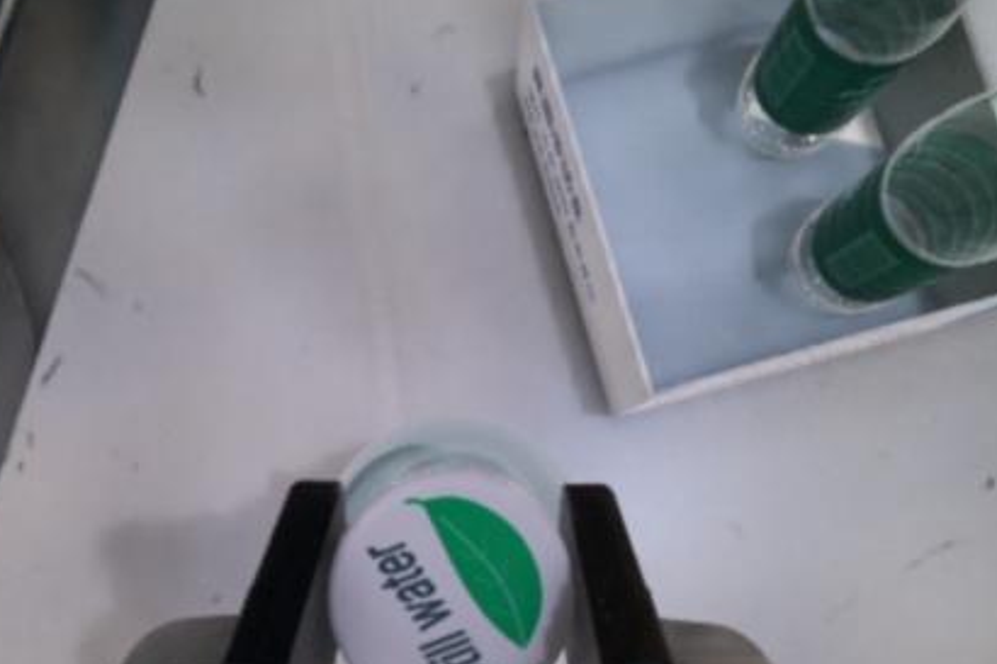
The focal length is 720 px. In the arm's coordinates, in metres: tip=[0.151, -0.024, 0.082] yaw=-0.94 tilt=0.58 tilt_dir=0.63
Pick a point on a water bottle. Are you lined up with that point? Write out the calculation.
Water bottle: pixel (869, 18)
Spot straight below the gripper: (455, 533)
Gap right in the image ≈ 0.162 m
Gap up in the image ≈ 0.193 m
Image right, in the arm's axes = (cos(yaw), sin(yaw)) = (cos(-0.94), sin(-0.94)) = (0.590, -0.808)
Image up, in the arm's axes = (-sin(yaw), cos(yaw)) = (0.808, 0.590)
Move = gap right · image right + gap up · image up = 0.162 · (0.590, -0.808) + 0.193 · (0.808, 0.590) = (0.252, -0.017) m
New position = tip + move = (0.151, -0.024) + (0.252, -0.017) = (0.403, -0.041) m
Length of the move = √(0.252² + (-0.017)²) = 0.253 m
Lined up (within 0.02 m)? 0.253 ≥ 0.02, so no
